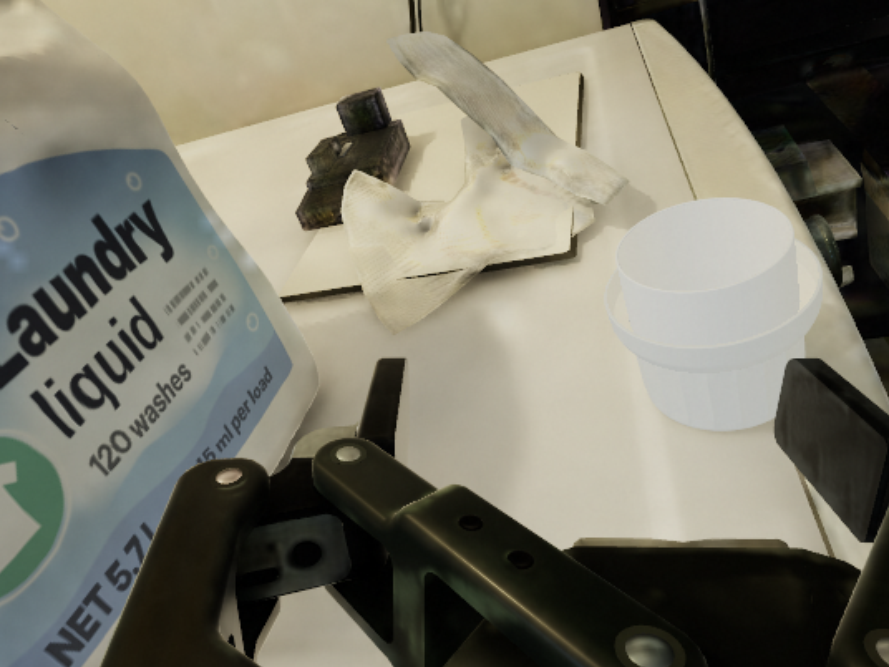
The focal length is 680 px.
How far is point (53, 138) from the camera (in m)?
0.22
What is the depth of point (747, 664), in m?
0.07
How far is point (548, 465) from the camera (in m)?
0.26
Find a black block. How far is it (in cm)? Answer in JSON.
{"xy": [390, 145], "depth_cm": 51.5}
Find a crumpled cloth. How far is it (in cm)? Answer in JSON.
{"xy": [378, 216], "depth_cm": 42.3}
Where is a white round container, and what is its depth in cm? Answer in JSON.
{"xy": [714, 327], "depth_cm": 21.9}
